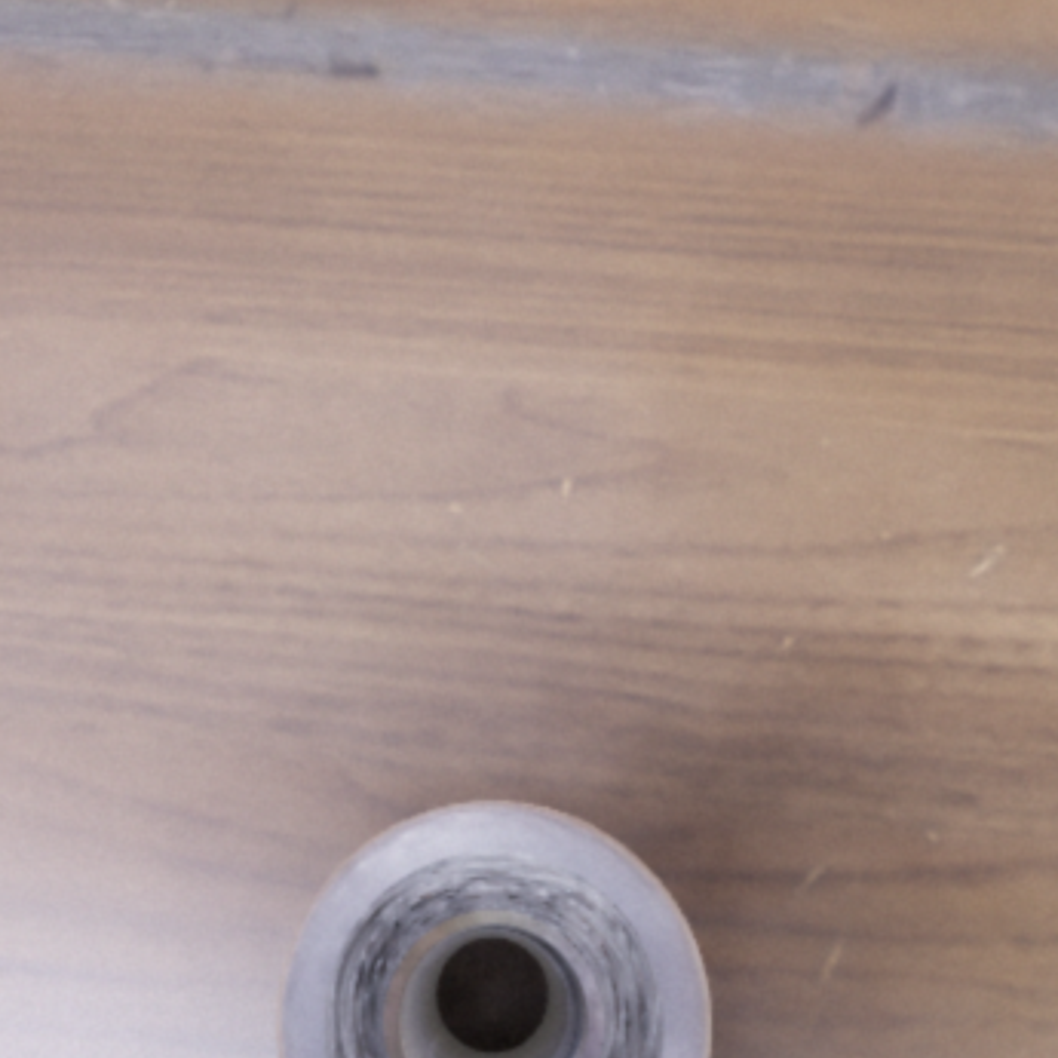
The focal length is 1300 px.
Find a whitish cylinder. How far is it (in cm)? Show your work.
Pixel: (354, 1016)
Opposite edges: (273, 1025), (714, 1025)
Size in the image = 714 − 273 = 441 px
Physical size ≈ 4.7 cm
Distance from the camera = focal length × physical size ÷ size in the image = 1300 × 4.7 ÷ 441 = 13.9 cm
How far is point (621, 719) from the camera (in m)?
0.249
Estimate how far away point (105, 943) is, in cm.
24.1
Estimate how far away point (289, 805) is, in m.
0.246
